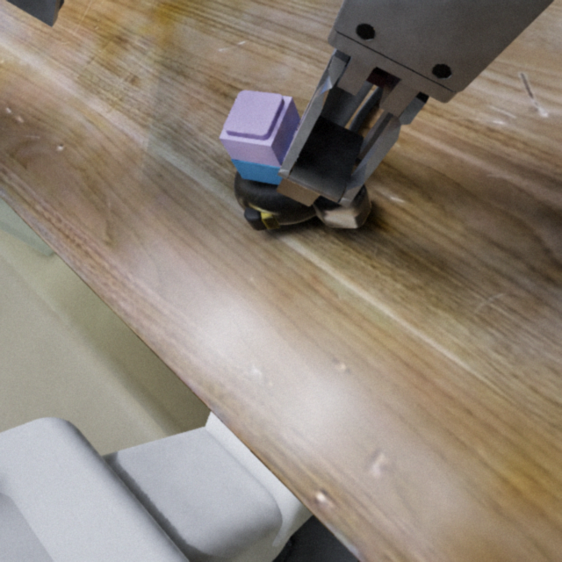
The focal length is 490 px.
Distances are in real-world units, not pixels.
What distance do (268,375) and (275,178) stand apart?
0.376ft

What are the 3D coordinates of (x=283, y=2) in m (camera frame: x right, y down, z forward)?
(0.002, -0.229, 0.401)

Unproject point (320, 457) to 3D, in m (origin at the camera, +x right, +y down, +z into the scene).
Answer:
(0.021, 0.095, 0.261)

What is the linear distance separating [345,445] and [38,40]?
0.487 metres

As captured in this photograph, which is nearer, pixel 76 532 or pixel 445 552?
pixel 445 552

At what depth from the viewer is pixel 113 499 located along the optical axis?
0.508 m

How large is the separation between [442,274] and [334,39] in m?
0.175

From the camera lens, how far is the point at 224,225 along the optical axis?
0.336m

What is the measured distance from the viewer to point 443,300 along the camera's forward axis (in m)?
0.272

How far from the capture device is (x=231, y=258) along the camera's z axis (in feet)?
1.064

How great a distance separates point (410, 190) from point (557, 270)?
9.5cm

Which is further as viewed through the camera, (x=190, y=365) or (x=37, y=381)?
(x=37, y=381)

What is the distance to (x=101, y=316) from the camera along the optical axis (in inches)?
56.26

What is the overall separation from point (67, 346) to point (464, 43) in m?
1.491

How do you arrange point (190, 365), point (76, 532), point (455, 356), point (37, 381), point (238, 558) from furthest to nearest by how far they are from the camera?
1. point (37, 381)
2. point (238, 558)
3. point (76, 532)
4. point (190, 365)
5. point (455, 356)

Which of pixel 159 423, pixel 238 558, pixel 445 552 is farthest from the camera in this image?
pixel 159 423

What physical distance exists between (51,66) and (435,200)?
389mm

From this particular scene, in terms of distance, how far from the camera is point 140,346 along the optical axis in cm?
135.2

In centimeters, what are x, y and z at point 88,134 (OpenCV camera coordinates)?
(-16.4, -12.4, 41.3)

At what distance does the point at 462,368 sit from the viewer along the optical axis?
0.256 meters

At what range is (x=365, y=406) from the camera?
0.264 meters

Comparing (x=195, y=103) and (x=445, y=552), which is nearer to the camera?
(x=445, y=552)

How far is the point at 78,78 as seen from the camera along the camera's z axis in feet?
1.462
